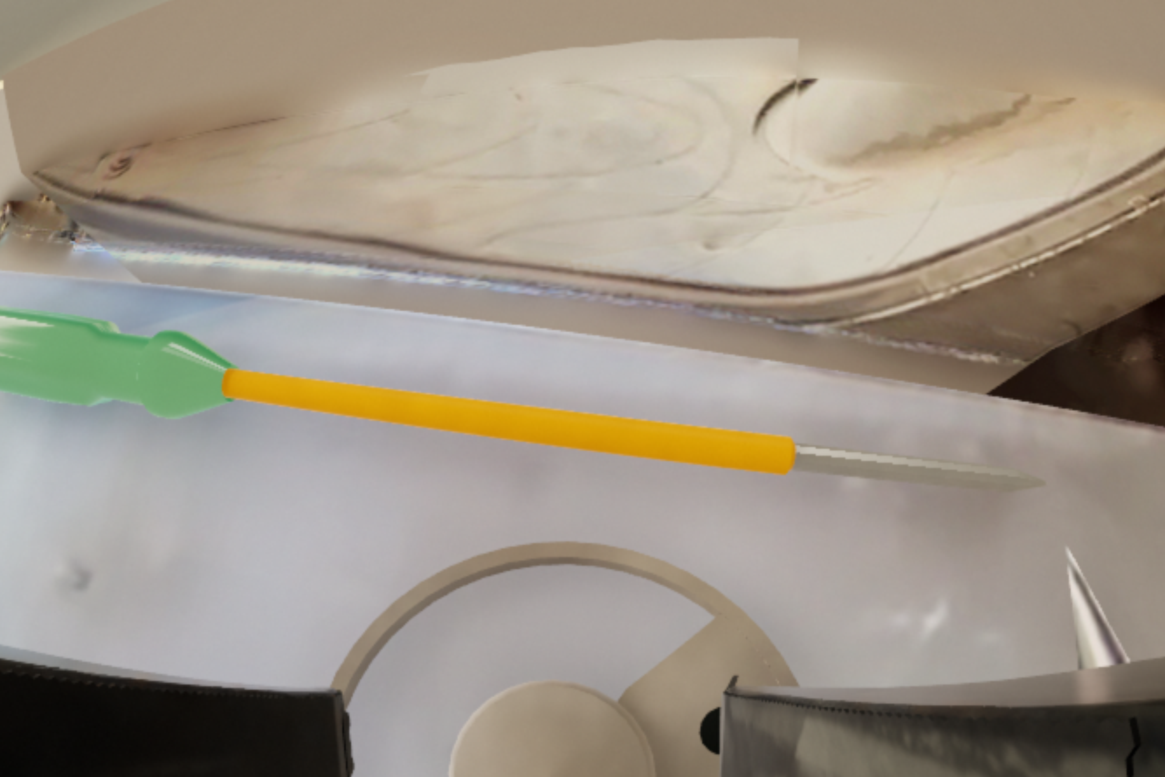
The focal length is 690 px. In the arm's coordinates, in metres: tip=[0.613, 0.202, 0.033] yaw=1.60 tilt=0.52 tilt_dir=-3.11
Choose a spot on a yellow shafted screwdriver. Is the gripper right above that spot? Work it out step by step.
Yellow shafted screwdriver: at (79, 360)
Where the gripper would land: (542, 747)
Offset right in the image ≈ -0.112 m
Offset up in the image ≈ 0.068 m
Image right, in the arm's axes = (cos(yaw), sin(yaw)) = (cos(1.60), sin(1.60)) = (-0.029, 1.000)
Image up, in the arm's axes = (-sin(yaw), cos(yaw)) = (-1.000, -0.029)
Move = offset right * image right + offset up * image up = -0.112 * (-0.029, 1.000) + 0.068 * (-1.000, -0.029) = (-0.065, -0.114) m
New position = tip + move = (0.613, 0.202) + (-0.065, -0.114) = (0.548, 0.088) m
Distance to move = sqrt((-0.065)^2 + (-0.114)^2) = 0.131 m
Lined up (within 0.02 m)? 0.131 >= 0.02, so no
